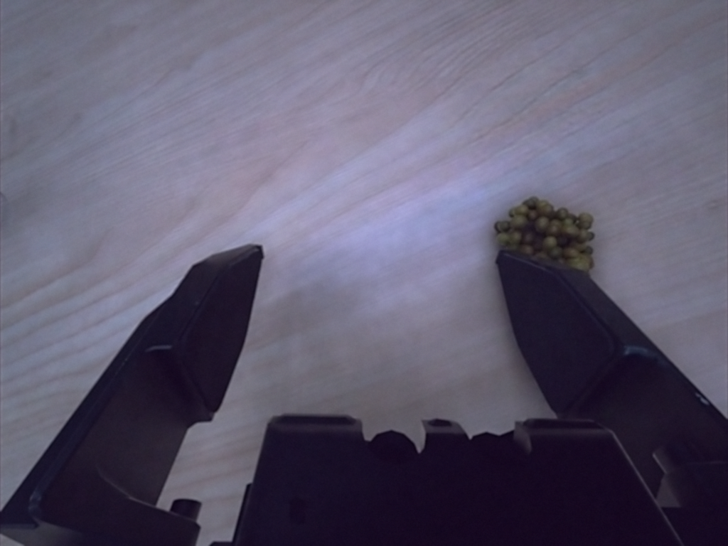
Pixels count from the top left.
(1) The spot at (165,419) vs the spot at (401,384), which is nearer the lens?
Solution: The spot at (165,419)
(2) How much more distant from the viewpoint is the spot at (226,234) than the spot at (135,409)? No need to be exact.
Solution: 8 cm
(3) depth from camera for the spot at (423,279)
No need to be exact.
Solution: 12 cm
